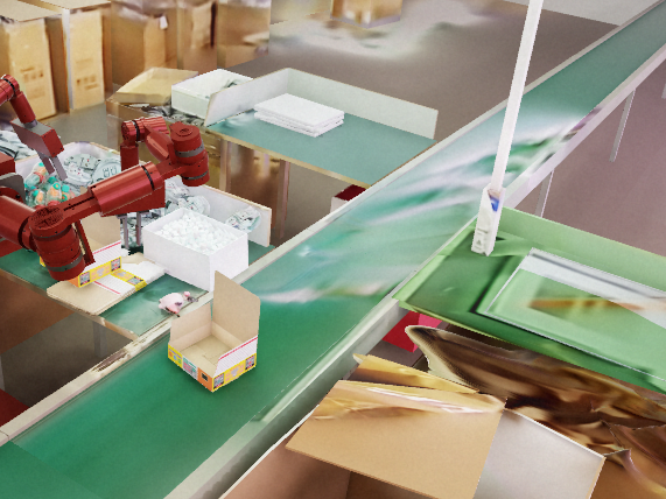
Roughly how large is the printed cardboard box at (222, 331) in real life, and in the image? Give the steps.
Physical size ≈ 24.7 cm
Endpoints: (189, 374), (253, 293)
Apparent size = √((253 - 189)² + (374 - 293)²) = 103 px
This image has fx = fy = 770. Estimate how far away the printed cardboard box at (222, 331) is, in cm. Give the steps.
Distance from the camera = focal length · physical size / apparent size = 770 · 24.7 / 103 = 184.7 cm
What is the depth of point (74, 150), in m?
2.64
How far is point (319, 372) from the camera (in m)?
1.94
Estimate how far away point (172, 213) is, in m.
2.32
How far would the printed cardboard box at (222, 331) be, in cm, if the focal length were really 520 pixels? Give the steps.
Distance from the camera = focal length · physical size / apparent size = 520 · 24.7 / 103 = 124.7 cm
